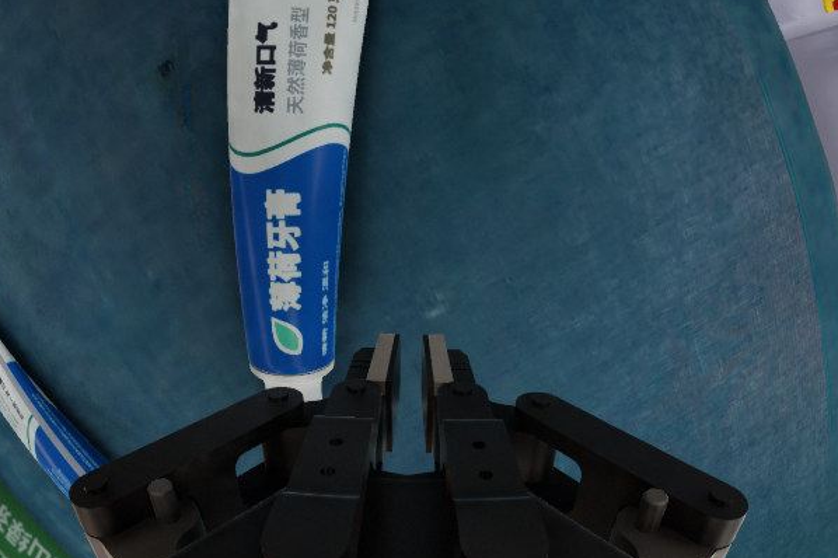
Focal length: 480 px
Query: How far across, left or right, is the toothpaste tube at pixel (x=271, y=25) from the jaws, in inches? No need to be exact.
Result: left by 2 in
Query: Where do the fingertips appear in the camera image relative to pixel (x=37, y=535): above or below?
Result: above
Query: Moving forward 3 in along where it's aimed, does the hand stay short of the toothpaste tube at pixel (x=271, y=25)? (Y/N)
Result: N
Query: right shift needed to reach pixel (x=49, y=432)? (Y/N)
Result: N
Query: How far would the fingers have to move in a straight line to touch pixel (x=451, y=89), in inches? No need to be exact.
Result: about 5 in
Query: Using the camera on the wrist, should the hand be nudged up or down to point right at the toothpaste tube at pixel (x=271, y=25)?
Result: up
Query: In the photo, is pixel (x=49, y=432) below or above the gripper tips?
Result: below
